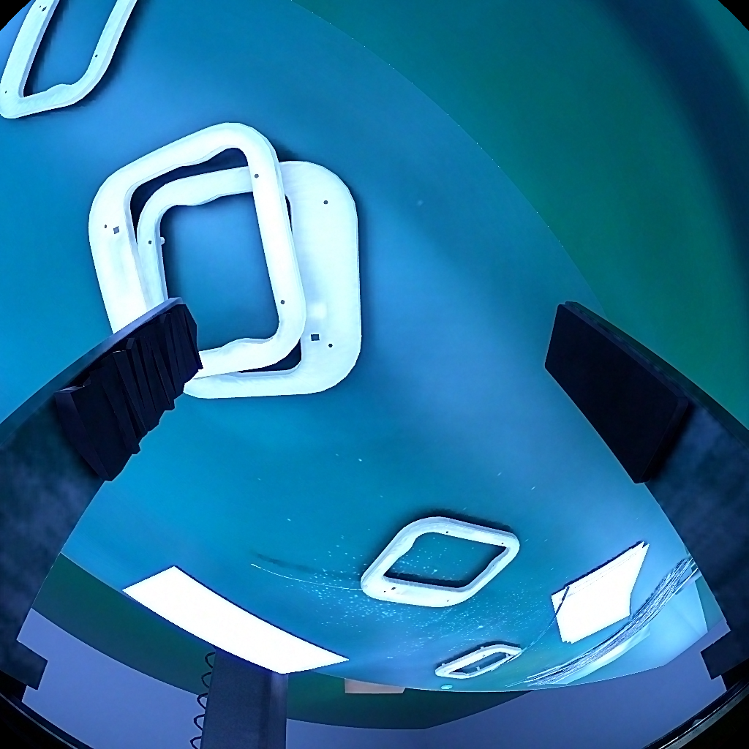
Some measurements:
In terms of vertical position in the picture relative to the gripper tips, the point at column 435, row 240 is further up.
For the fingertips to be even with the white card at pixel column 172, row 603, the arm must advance 2.1 centimeters.
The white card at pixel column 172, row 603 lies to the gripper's left.
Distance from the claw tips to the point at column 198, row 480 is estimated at 14.8 centimeters.
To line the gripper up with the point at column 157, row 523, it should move 14.2 centimeters left and 14.3 centimeters down.
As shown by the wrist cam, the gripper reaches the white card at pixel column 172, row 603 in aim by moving down.
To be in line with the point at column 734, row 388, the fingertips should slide 31.3 centimeters right.
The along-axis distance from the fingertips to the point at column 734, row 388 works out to 7.4 centimeters.
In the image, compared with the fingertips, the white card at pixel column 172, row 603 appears lower.
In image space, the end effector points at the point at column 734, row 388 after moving down.
